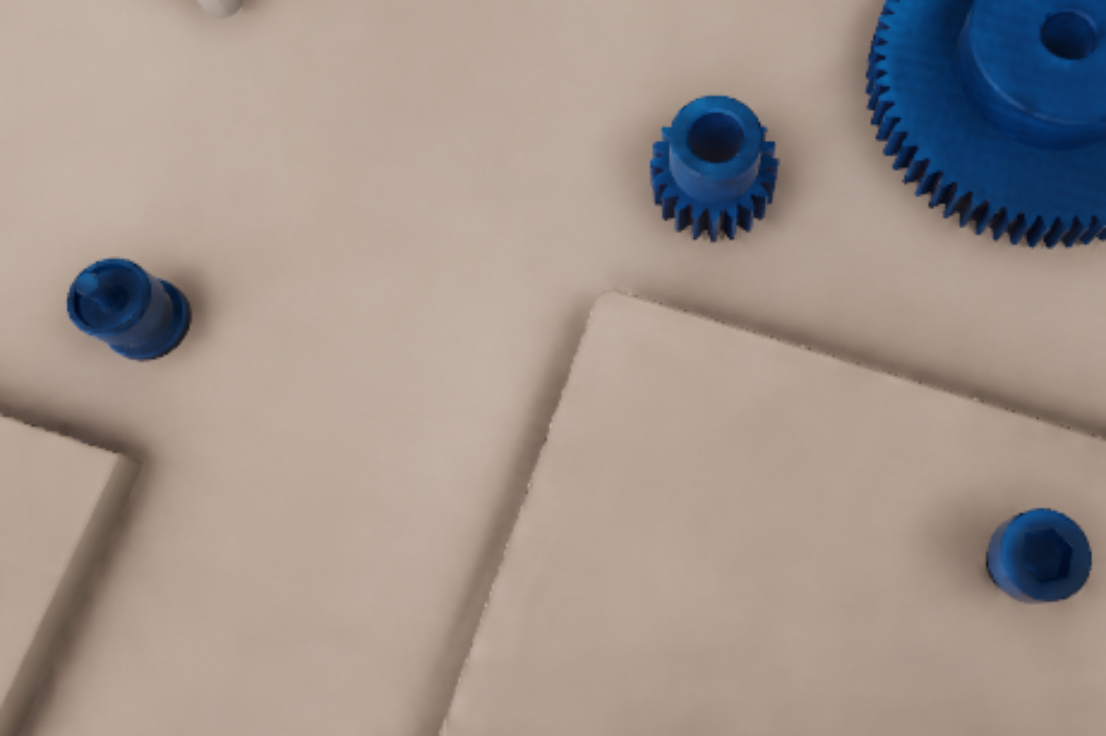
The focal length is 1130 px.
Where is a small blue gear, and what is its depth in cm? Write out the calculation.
Location: (692, 176)
Opposite edges: (652, 159), (777, 177)
Size in the image = sqrt((777 - 652)**2 + (177 - 159)**2) = 126 px
Physical size ~ 2.1 cm
Depth = focal length * physical size / size in the image = 1130 * 2.1 / 126 = 18.8 cm
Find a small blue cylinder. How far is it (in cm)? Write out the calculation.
Location: (1028, 574)
Opposite edges: (986, 556), (1091, 556)
Size in the image = 1091 - 986 = 105 px
Physical size ~ 1.4 cm
Depth = focal length * physical size / size in the image = 1130 * 1.4 / 105 = 15.1 cm
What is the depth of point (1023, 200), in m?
0.192
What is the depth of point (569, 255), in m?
0.200
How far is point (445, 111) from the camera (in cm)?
20.8
